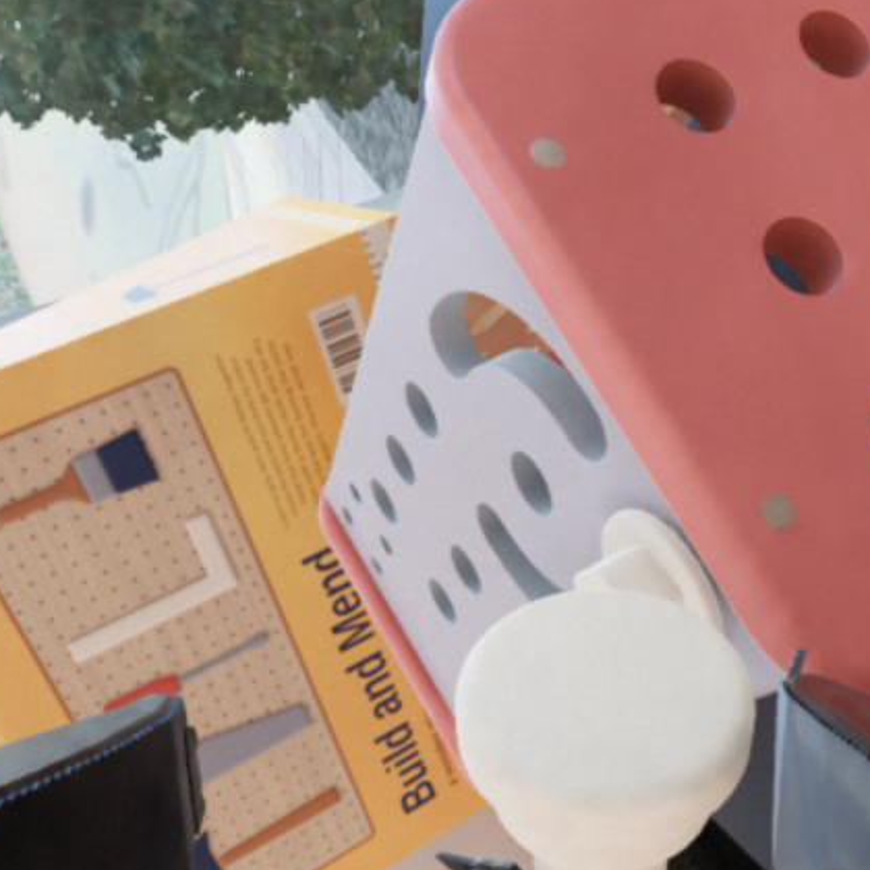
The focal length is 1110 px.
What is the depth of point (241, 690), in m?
0.625
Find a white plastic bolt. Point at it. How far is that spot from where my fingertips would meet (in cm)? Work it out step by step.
Where the fingertips would meet: at (487, 748), depth ≈ 9.5 cm
White plastic bolt: at (583, 759), depth ≈ 9.0 cm
Ahead = object depth − fingertip depth = 9.0 − 9.5 = -0.5 cm
Right of the fingertips ≈ 0.8 cm
Down from the fingertips ≈ 0.0 cm
Distance = √(ahead² + right² + down²) = √((-0.5)² + 0.8² + 0.0²) = 0.9 cm
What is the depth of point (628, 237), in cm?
18.2
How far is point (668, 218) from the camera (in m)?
0.185
